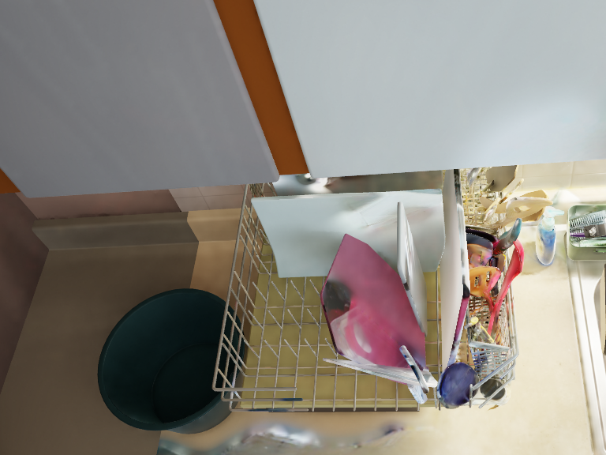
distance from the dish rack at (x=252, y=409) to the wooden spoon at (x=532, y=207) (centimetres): 63
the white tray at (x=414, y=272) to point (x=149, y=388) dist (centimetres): 72
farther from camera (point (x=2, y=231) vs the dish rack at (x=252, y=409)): point (x=2, y=231)
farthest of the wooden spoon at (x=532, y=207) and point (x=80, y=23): wooden spoon at (x=532, y=207)
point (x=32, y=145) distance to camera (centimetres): 115
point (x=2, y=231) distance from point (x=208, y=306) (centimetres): 59
